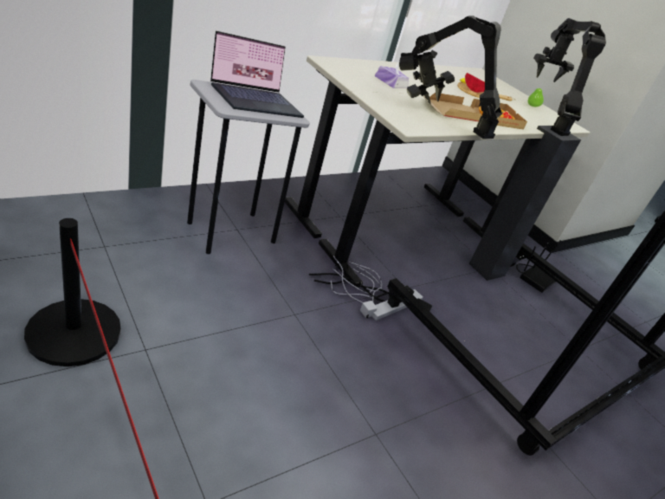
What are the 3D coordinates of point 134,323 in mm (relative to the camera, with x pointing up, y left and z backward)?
(-270, 721, -1937)

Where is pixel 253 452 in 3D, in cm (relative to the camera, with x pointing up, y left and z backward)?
(-62.8, 24.5, -164.5)

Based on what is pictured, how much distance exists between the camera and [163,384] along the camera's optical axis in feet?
5.781

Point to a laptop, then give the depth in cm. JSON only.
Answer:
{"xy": [261, 73], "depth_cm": 224.3}

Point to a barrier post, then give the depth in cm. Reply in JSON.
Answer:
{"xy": [94, 327], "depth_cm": 183.6}

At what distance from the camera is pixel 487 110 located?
6.519 ft

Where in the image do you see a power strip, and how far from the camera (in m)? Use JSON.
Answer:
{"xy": [371, 310], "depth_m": 2.249}

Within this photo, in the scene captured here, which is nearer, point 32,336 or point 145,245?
point 32,336

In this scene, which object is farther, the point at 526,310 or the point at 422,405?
the point at 526,310

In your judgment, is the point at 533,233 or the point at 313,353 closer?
the point at 313,353

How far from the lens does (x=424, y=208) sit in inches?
125.47

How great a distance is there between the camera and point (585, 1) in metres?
2.752

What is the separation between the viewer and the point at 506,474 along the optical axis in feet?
5.935

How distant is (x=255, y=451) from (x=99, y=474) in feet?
1.461

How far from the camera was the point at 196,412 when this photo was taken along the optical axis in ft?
5.603

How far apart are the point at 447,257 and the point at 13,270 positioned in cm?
198.0

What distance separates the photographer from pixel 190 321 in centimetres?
201.0

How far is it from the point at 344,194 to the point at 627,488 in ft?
6.349

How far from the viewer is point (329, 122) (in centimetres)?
242.4

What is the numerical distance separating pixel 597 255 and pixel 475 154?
977 mm
